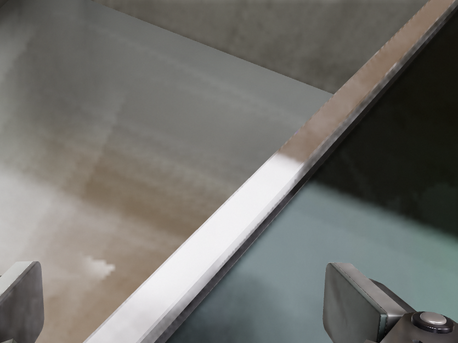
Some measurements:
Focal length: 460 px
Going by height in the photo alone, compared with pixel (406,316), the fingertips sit higher.
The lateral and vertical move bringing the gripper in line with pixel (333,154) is 8.3cm right and 2.9cm up.
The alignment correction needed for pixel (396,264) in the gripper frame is 10.1cm right and 1.8cm down.
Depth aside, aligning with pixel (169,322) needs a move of 0.6cm left and 3.5cm down.
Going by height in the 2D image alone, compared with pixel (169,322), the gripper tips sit higher.
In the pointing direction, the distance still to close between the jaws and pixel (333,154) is 10.7cm.
